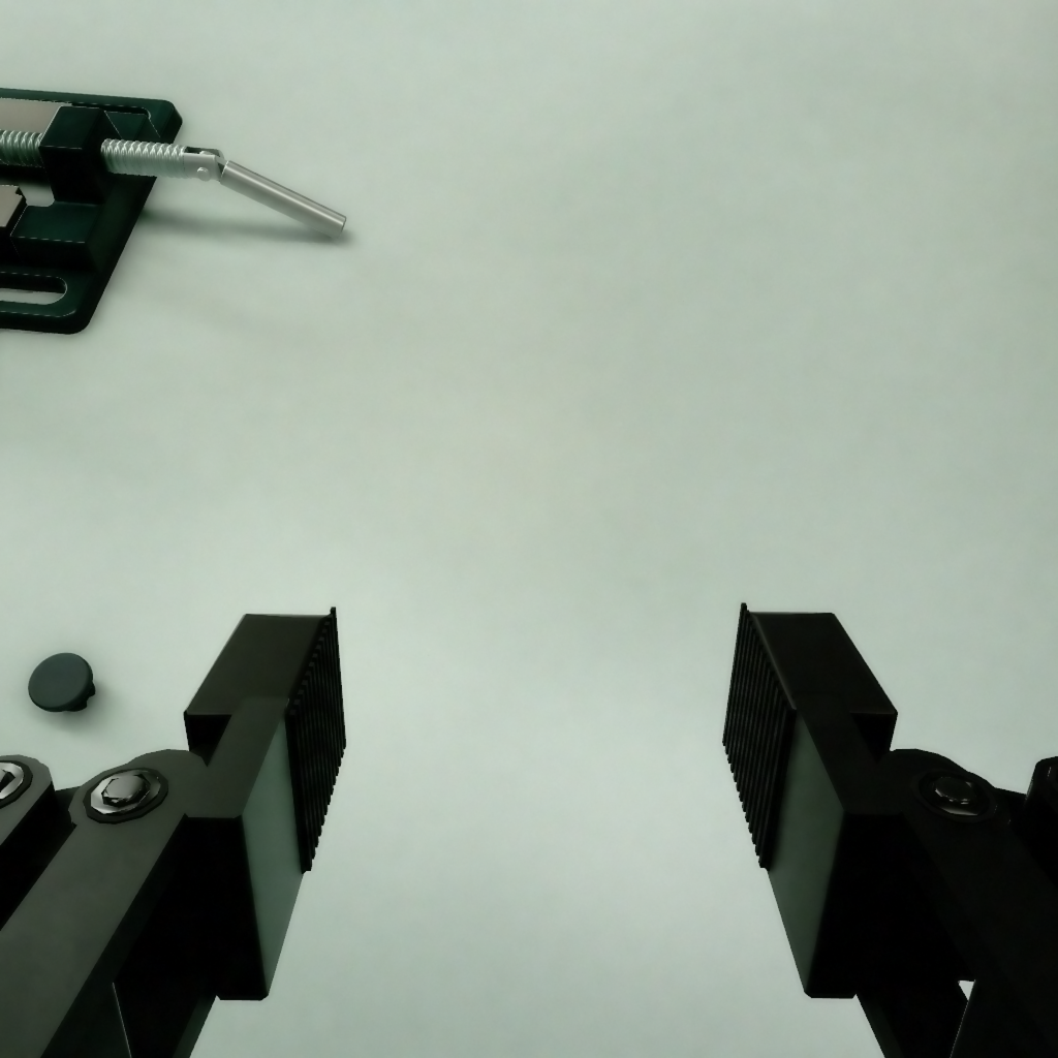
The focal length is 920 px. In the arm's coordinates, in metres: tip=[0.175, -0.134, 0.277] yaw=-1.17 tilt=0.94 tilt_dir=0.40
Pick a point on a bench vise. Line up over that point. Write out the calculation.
Bench vise: at (102, 144)
Going straight down, the gripper lands at: (534, 908)
Offset right in the image ≈ -0.174 m
Offset up in the image ≈ 0.287 m
Image right, in the arm's axes = (cos(yaw), sin(yaw)) = (cos(-1.17), sin(-1.17)) = (0.390, -0.921)
Image up, in the arm's axes = (-sin(yaw), cos(yaw)) = (0.921, 0.390)
Move = offset right · image right + offset up · image up = -0.174 · (0.390, -0.921) + 0.287 · (0.921, 0.390) = (0.196, 0.272) m
Target = tip + move = (0.175, -0.134) + (0.196, 0.272) = (0.371, 0.138) m
Distance to move = √(0.196² + 0.272²) = 0.335 m
Lined up to begin with (within 0.02 m)? 0.335 ≥ 0.02, so no
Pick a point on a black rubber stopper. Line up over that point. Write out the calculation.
Black rubber stopper: at (57, 692)
Going straight down, the gripper lands at: (534, 908)
Offset right in the image ≈ -0.149 m
Offset up in the image ≈ 0.062 m
Image right, in the arm's axes = (cos(yaw), sin(yaw)) = (cos(-1.17), sin(-1.17)) = (0.390, -0.921)
Image up, in the arm's axes = (-sin(yaw), cos(yaw)) = (0.921, 0.390)
Move = offset right · image right + offset up · image up = -0.149 · (0.390, -0.921) + 0.062 · (0.921, 0.390) = (-0.001, 0.161) m
Target = tip + move = (0.175, -0.134) + (-0.001, 0.161) = (0.174, 0.027) m
Distance to move = √((-0.001)² + 0.161²) = 0.161 m
Lined up to begin with (within 0.02 m)? 0.161 ≥ 0.02, so no
